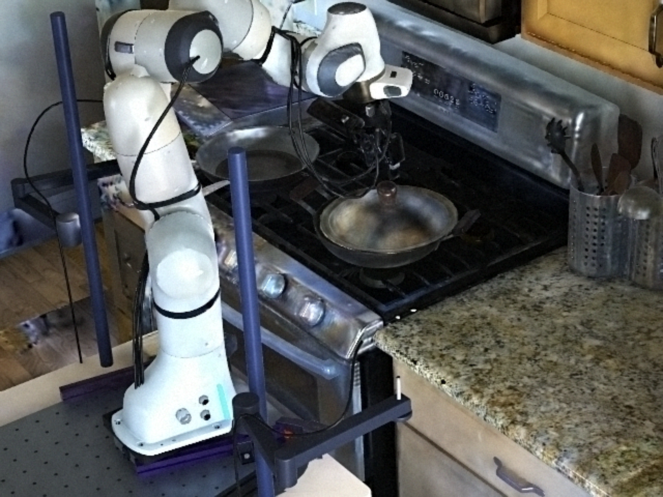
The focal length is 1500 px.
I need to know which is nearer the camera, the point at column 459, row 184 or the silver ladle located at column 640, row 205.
the silver ladle located at column 640, row 205
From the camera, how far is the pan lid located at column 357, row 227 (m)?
2.9 m
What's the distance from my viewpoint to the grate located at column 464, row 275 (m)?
2.9 m
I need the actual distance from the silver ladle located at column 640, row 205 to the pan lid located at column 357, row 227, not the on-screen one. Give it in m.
0.5 m
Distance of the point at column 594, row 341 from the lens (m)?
2.7 m
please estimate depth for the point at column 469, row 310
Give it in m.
2.8 m
